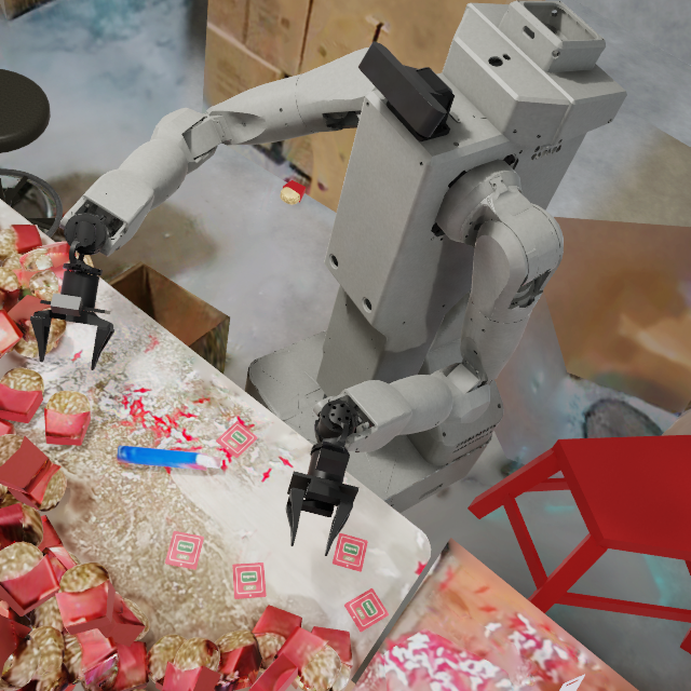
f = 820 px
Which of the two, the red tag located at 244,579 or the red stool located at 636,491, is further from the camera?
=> the red stool
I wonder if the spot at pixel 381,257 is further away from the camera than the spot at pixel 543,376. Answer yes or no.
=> no
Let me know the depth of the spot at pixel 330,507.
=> 1.25 meters
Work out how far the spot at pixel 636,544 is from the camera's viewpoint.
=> 1.80 meters
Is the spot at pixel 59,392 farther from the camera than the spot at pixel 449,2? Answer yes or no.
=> no
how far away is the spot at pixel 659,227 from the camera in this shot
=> 2.22 meters
